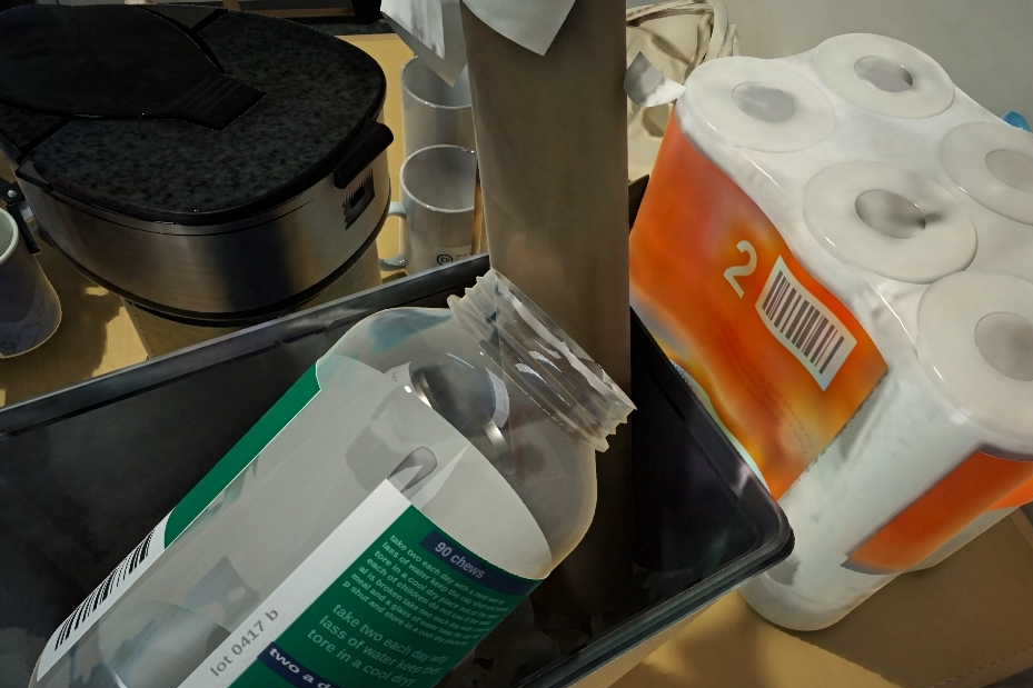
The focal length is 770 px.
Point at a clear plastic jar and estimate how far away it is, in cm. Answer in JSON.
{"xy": [338, 536], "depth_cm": 16.3}
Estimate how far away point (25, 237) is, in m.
0.569
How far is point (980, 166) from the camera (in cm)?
48.0
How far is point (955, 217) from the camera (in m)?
0.444
